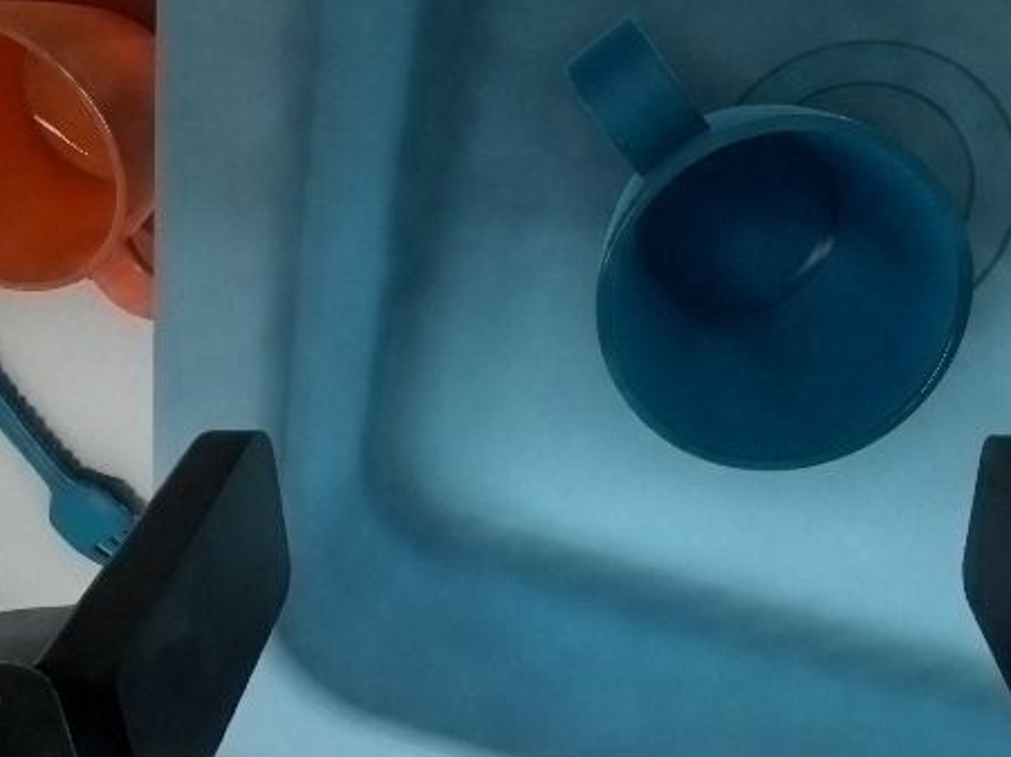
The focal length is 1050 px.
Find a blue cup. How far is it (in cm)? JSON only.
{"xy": [776, 328], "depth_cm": 20.0}
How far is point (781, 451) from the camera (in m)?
0.17
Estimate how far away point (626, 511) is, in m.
0.23
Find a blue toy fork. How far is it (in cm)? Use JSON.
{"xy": [77, 509], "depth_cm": 30.0}
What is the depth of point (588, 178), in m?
0.20
